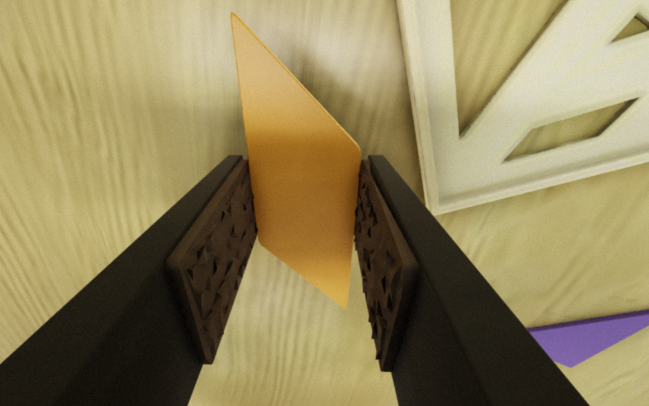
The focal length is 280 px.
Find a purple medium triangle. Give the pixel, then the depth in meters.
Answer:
(561,341), 0.162 meters

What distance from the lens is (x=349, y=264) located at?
8.9 centimetres

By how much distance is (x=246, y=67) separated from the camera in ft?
0.207

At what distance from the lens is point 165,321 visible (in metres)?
0.036

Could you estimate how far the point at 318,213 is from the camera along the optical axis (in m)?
0.081

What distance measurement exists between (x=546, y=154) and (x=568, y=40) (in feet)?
0.122

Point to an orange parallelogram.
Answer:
[326,167]

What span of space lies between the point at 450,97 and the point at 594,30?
42 mm

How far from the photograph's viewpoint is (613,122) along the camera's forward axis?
0.107 m

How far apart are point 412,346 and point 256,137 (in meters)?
0.057

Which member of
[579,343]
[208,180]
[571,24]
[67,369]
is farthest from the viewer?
[579,343]

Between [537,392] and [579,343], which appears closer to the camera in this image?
[537,392]

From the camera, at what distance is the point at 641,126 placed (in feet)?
0.354

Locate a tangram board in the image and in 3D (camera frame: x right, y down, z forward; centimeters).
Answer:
(532, 99), at (7.0, -3.5, 10.3)

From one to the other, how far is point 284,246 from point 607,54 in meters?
0.118

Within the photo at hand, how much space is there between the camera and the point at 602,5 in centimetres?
9.1

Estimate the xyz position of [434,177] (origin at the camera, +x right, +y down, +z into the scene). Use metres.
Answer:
(0.042, -0.009, 0.111)

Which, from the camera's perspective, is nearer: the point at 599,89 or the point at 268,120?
the point at 268,120

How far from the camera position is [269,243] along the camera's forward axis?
0.085 metres

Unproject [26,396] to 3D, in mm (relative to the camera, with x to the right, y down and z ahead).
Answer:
(-24, 16, 20)
